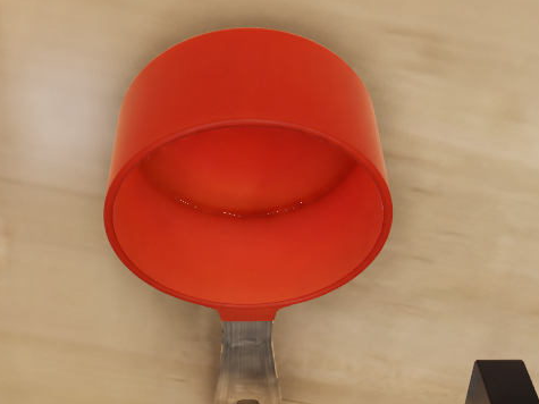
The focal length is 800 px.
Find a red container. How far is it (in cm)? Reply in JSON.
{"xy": [204, 208], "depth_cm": 21.3}
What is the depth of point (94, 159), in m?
0.209
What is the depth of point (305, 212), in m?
0.209
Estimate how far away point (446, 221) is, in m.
0.218
